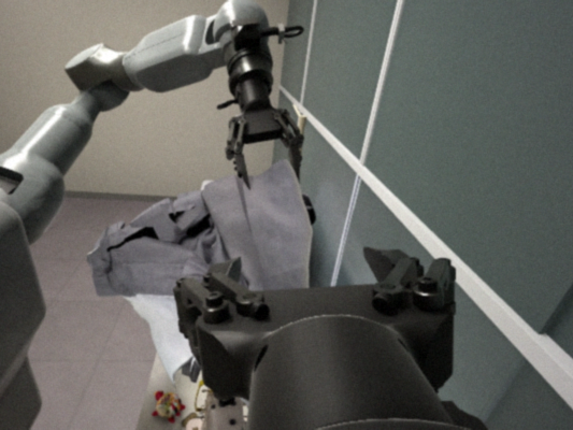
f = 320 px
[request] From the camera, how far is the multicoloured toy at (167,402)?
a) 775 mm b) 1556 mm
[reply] a) 775 mm
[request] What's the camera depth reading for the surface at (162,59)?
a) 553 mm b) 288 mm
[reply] a) 553 mm
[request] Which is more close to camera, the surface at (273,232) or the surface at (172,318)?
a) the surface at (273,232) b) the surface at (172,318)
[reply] a) the surface at (273,232)
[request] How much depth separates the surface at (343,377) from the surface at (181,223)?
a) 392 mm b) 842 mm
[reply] a) 392 mm
